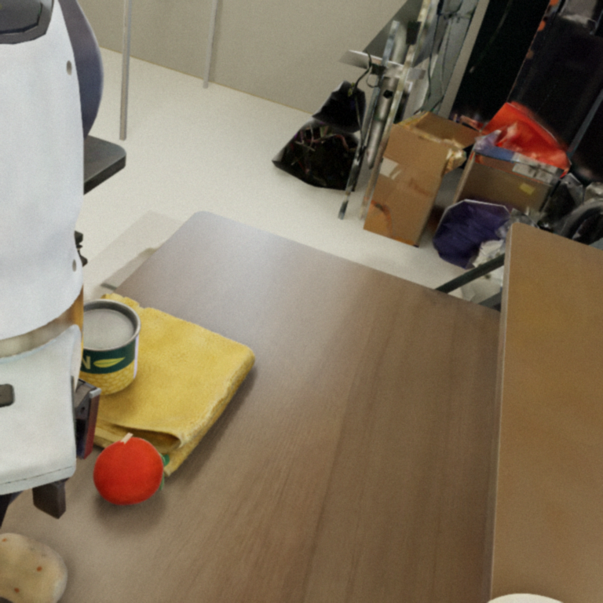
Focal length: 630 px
1. What's the depth to the red plushie at 129,466?
[A] 46.8 cm
[B] 22.8 cm
[A] 46.8 cm
2. Distance of the spot at 23,165 from the lens?
[A] 3.0 cm
[B] 5.8 cm
[C] 21.6 cm
[D] 11.2 cm
[C] 21.6 cm
3. What's the z-distance of the spot at 440,389 from the camera?
[A] 148.9 cm
[B] 68.1 cm
[C] 100.7 cm
[B] 68.1 cm
4. Which is more close to camera, the spot at 118,542 or the spot at 27,587?
[A] the spot at 118,542
[B] the spot at 27,587
[B] the spot at 27,587
5. What's the camera's distance to the spot at 85,489?
[A] 94.4 cm
[B] 49.6 cm
[C] 26.1 cm
[B] 49.6 cm
6. How far does the spot at 341,533 lie from the point of view of this shot?
[A] 95.8 cm
[B] 179.0 cm
[C] 51.2 cm
[C] 51.2 cm
